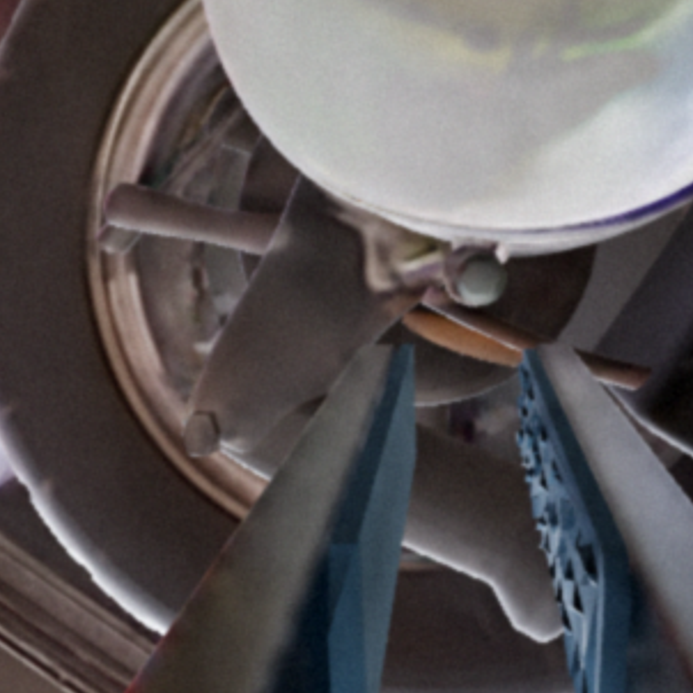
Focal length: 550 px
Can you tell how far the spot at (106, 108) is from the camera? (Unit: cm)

25.7

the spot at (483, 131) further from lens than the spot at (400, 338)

no

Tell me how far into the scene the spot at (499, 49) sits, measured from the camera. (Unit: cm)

7.3

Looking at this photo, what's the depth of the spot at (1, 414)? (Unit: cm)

26.7

